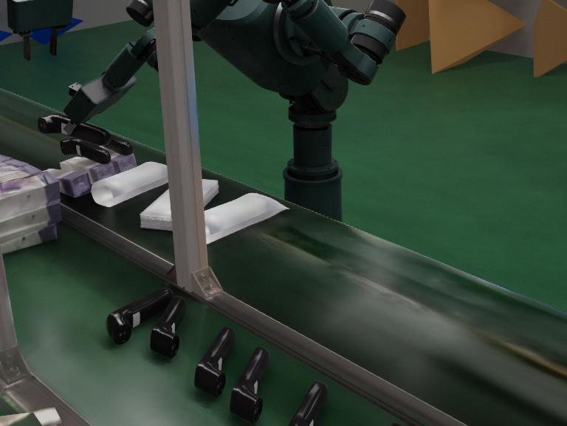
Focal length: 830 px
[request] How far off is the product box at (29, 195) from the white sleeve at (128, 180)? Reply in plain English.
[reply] From the white sleeve at (128, 180) to the product box at (29, 195) it is 29 centimeters.
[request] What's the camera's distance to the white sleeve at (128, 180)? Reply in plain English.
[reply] In this image, the depth of the white sleeve at (128, 180) is roughly 183 centimeters.
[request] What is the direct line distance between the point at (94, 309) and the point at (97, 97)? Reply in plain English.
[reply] The Euclidean distance from the point at (94, 309) to the point at (97, 97) measures 43 centimeters.
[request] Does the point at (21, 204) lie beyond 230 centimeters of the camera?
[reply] no
